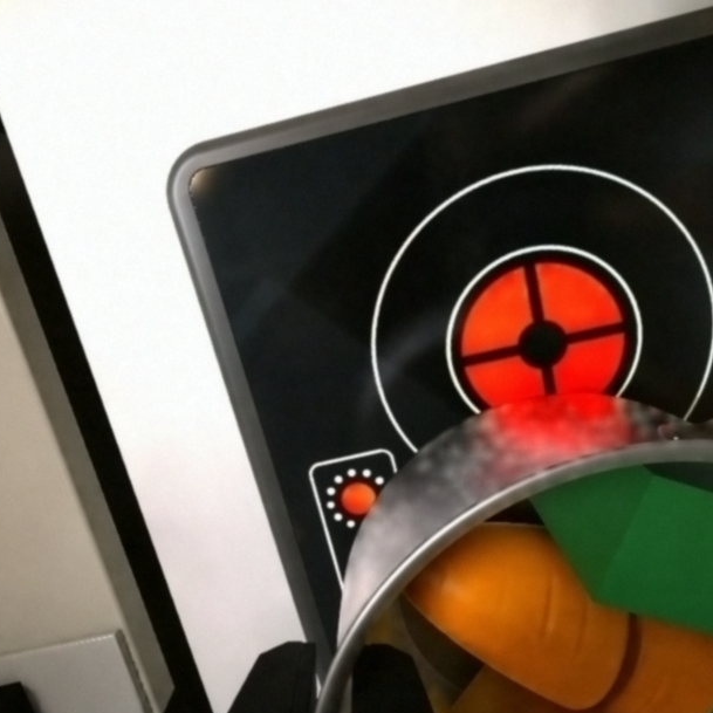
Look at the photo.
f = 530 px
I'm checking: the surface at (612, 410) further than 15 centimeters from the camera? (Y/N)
N
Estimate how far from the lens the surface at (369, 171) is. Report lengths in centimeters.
15.3 centimeters
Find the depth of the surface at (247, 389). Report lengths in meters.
0.171 meters
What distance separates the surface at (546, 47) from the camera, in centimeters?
14.7 centimeters
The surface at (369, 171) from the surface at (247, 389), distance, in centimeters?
7.8 centimeters
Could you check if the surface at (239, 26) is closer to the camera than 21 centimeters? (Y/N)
Y
